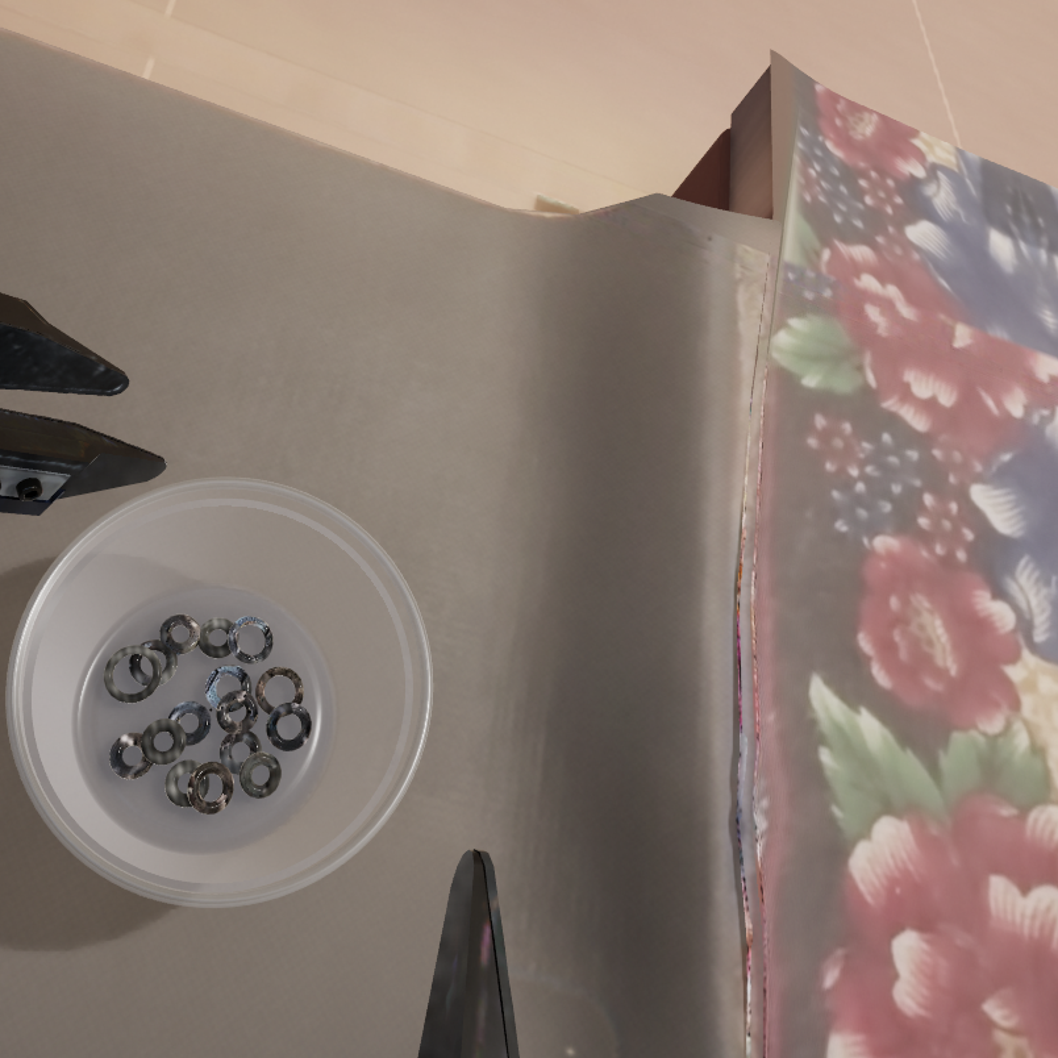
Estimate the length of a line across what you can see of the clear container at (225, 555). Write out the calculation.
True span: about 12.2 cm
Edges: (219, 477), (219, 907)
Apparent span = 907 - 477 = 430 px
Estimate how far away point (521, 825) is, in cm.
33.1
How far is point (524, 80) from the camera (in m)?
0.80
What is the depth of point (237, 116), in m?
0.46
